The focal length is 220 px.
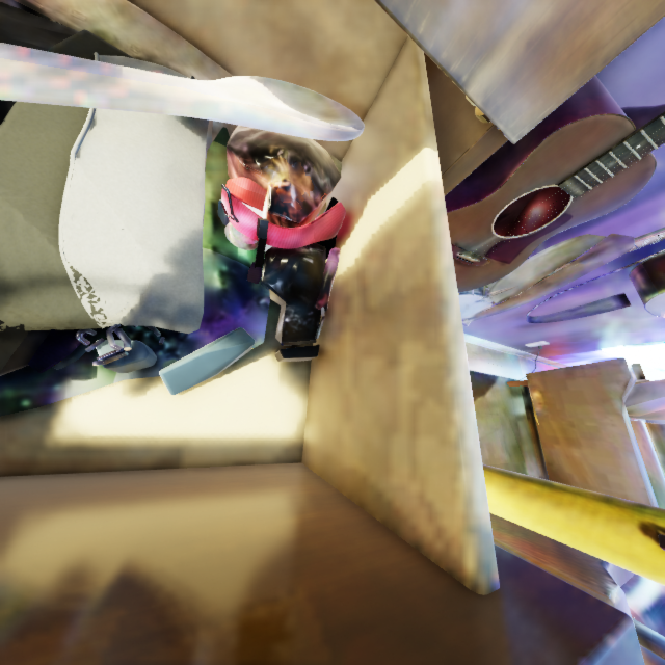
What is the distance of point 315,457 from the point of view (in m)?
0.18

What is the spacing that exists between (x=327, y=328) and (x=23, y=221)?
190mm

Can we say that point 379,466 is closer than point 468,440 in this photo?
No

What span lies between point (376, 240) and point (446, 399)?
4.72 inches

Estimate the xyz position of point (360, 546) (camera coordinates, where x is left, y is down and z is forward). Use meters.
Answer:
(-0.011, 0.083, 0.085)

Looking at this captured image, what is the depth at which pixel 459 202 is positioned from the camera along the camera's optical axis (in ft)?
1.45

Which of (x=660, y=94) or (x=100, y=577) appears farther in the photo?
(x=660, y=94)

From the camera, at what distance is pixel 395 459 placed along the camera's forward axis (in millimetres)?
104

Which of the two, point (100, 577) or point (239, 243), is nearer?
point (100, 577)

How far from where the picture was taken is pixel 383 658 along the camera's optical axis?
4.7cm

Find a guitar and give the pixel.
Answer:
(654, 298)

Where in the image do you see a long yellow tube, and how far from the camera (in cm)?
(629, 525), 21.0 cm

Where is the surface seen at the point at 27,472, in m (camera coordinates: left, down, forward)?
(0.179, 0.082, 0.128)

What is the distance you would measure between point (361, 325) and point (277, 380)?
103 millimetres

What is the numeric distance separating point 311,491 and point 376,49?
0.35 metres

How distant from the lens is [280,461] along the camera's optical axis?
0.19m

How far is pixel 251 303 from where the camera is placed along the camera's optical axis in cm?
19.0

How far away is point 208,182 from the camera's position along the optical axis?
0.18 metres

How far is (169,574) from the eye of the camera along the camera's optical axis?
65mm

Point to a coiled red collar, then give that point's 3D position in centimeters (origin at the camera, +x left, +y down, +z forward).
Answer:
[238,190], at (6.9, -10.5, 16.1)
